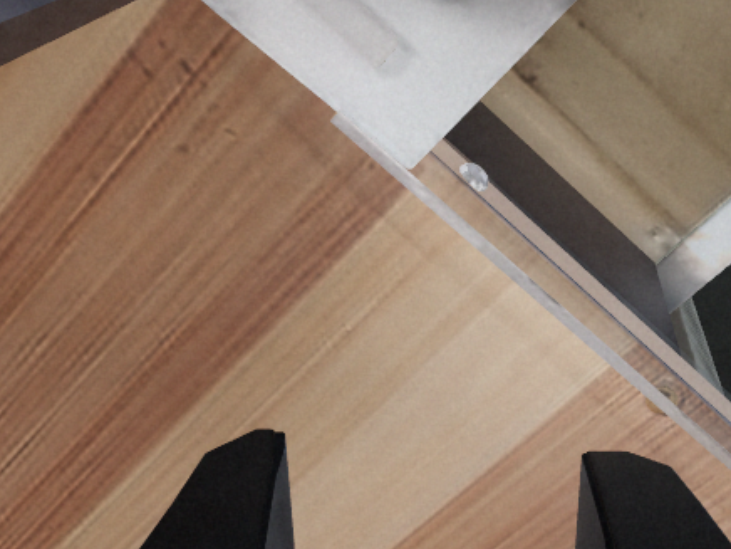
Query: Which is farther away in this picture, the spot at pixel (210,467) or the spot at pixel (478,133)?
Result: The spot at pixel (478,133)
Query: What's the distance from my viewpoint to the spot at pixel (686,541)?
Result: 11.9 cm
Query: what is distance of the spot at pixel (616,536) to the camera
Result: 12.0 cm
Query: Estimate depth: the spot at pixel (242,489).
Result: 13.5 cm
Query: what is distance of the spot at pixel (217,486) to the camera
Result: 13.6 cm
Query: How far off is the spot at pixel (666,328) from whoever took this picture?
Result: 24.0 cm
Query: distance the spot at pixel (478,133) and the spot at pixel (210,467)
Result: 13.1 cm
